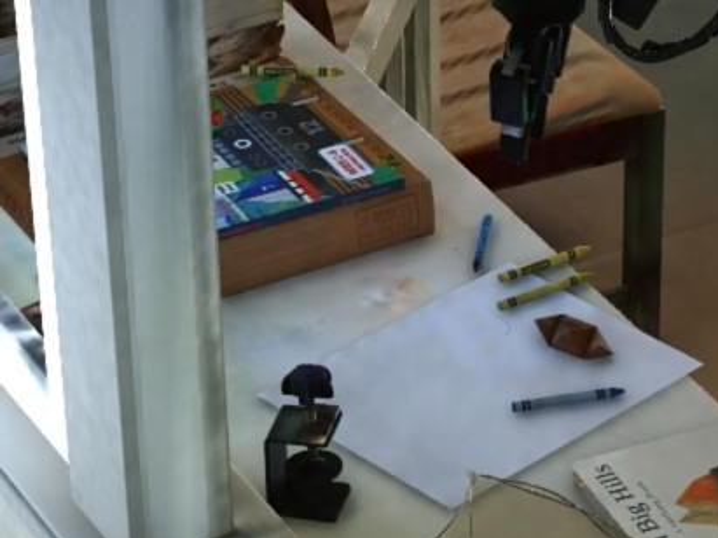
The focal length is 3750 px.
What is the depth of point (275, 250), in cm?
303.5
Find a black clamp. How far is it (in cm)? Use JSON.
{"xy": [308, 493], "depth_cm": 279.8}
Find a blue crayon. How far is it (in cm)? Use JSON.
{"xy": [587, 395], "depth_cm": 290.6}
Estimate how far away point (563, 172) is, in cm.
465.9
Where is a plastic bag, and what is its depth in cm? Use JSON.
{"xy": [533, 537], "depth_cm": 267.2}
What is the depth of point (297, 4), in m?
4.34
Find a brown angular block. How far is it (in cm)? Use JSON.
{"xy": [575, 334], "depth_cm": 295.7}
